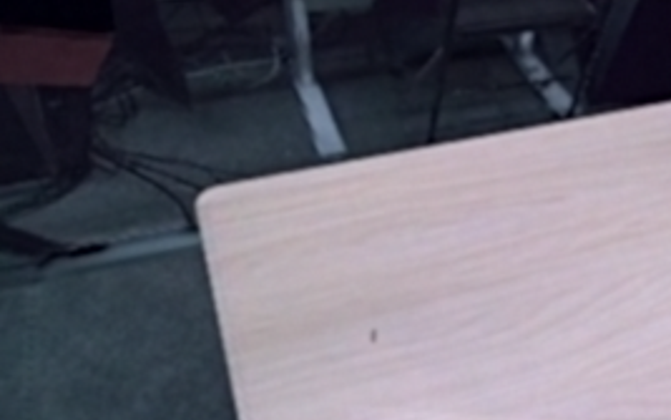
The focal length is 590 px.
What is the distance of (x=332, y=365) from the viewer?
44.0 centimetres

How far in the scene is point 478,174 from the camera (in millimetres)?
602

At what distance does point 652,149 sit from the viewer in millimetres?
620

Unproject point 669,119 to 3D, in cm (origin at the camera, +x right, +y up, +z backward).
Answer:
(39.3, 10.3, -66.0)

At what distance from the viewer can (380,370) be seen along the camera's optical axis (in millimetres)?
433

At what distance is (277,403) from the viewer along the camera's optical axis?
1.377 ft

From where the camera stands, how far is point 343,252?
53.0cm

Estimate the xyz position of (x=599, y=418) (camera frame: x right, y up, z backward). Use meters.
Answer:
(0.194, -0.152, -0.386)

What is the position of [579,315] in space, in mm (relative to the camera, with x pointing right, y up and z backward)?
(205, -88, -458)

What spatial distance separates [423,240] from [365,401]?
17.5 centimetres

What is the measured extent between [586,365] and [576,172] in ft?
0.801

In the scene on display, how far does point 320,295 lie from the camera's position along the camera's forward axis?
0.494 m

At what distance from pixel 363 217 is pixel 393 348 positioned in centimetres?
15.3

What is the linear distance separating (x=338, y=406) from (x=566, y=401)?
0.170 metres

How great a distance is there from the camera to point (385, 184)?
597 millimetres

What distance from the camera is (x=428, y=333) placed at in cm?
45.6
